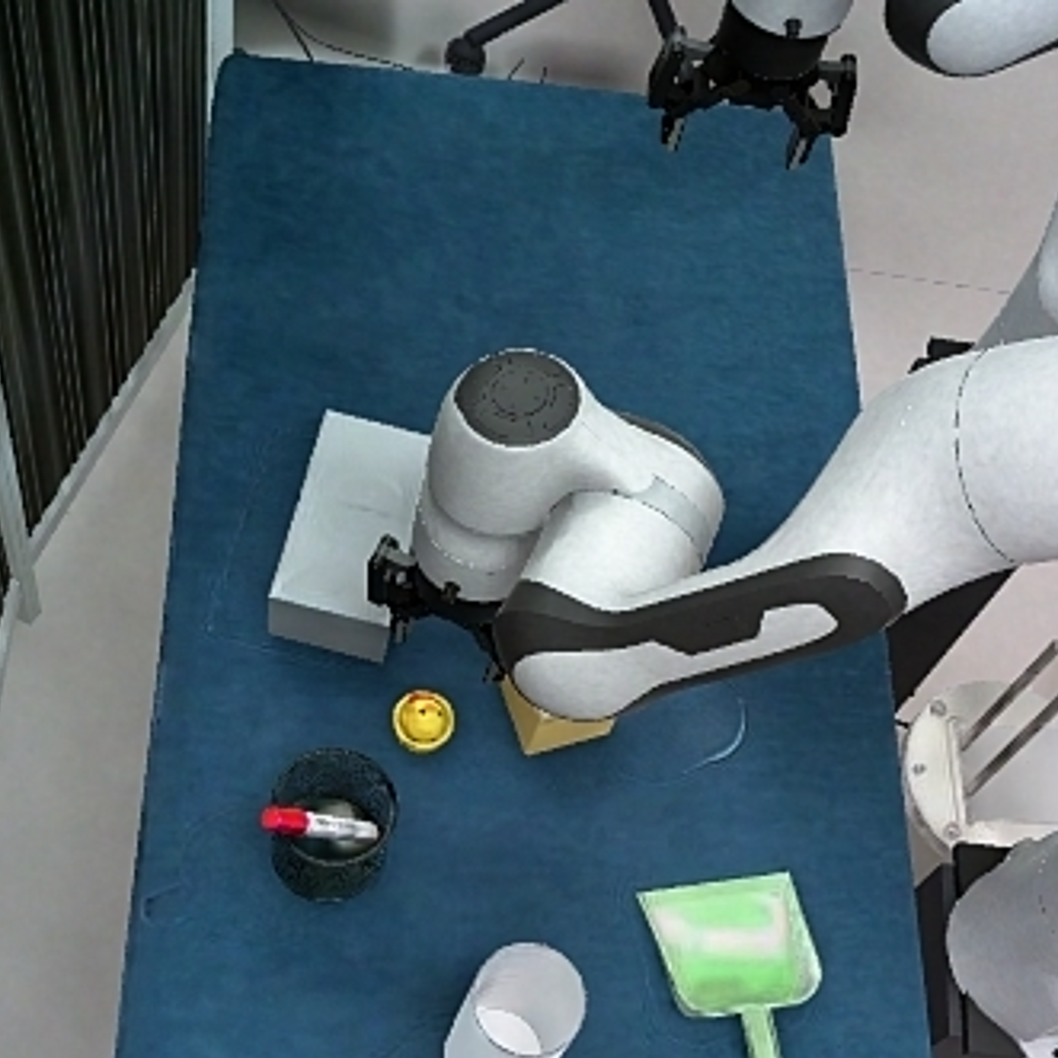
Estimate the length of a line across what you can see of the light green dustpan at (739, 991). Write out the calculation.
Actual size ≈ 11.7 cm
Opposite edges: (682, 1013), (820, 962)
Size in pixels = √((820 - 682)² + (1013 - 962)²) = 147 px
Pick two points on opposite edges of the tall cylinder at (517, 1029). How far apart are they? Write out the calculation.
Actual size ≈ 7.1 cm
Opposite edges: (466, 995), (558, 1056)
Size in pixels = √((558 - 466)² + (1056 - 995)²) = 110 px
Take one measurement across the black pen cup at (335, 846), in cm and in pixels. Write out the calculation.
Actual size ≈ 11.5 cm
Opposite edges: (335, 747), (335, 900)
Size in pixels = 900 - 747 = 153 px
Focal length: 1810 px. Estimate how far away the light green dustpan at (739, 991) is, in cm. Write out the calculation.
Distance from the camera = focal length · actual size / size in pixels = 1810 · 11.7 / 147 = 144.1 cm
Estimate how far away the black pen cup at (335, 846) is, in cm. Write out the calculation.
Distance from the camera = focal length · actual size / size in pixels = 1810 · 11.5 / 153 = 136.0 cm
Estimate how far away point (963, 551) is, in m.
0.89
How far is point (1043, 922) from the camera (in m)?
1.30
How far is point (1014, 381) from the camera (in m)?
0.85
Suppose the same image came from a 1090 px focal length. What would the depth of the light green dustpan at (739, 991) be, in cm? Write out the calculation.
Distance from the camera = focal length · actual size / size in pixels = 1090 · 11.7 / 147 = 86.8 cm
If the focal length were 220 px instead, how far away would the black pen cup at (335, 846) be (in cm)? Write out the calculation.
Distance from the camera = focal length · actual size / size in pixels = 220 · 11.5 / 153 = 16.5 cm
